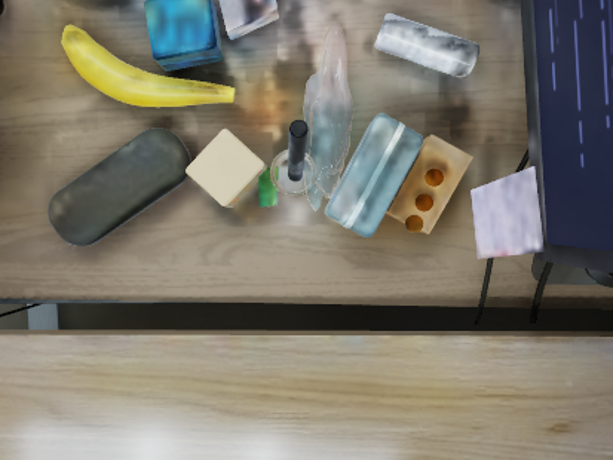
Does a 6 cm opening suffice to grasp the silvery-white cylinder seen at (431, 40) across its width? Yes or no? yes
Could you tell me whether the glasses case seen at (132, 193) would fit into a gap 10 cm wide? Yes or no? yes
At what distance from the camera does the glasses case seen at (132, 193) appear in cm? 61.4 cm
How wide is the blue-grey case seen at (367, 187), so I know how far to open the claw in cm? 5.2 cm
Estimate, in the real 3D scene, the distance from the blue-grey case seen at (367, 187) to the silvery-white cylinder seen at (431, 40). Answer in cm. 15.5 cm
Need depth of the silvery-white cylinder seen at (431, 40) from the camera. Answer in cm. 58.4 cm
